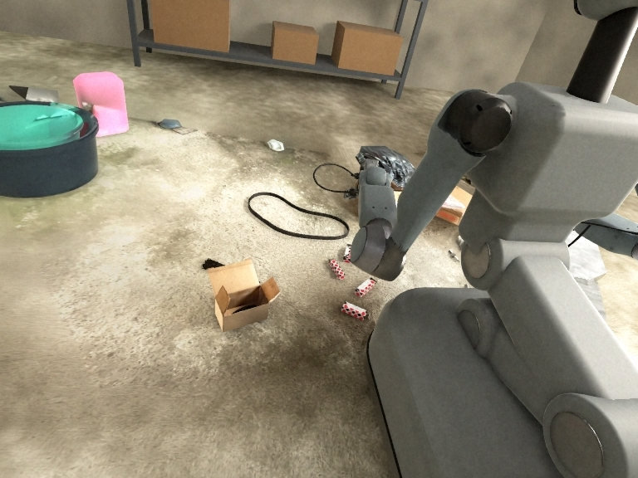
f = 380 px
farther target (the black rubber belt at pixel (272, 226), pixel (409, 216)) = the black rubber belt at pixel (272, 226)
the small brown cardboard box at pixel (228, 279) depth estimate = 1.19 metres
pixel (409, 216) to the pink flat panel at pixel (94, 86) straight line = 1.77 metres
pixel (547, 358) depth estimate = 0.70 metres
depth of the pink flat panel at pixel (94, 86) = 1.82 metres
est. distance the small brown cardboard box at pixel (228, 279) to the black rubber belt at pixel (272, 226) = 0.44 metres
